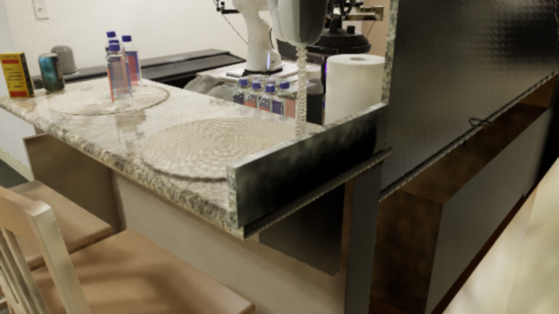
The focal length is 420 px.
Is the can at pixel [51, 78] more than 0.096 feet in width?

yes

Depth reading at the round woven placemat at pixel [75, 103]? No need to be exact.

4 feet

